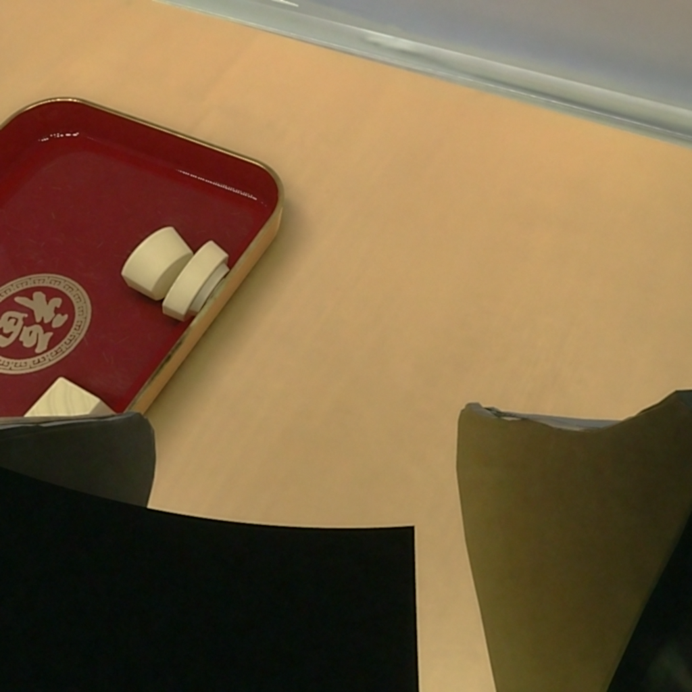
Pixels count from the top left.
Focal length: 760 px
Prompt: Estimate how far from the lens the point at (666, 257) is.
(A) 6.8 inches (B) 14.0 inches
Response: B

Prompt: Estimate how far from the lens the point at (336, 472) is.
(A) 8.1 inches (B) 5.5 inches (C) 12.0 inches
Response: C

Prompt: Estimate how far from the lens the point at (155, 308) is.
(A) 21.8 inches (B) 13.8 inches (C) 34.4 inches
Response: B

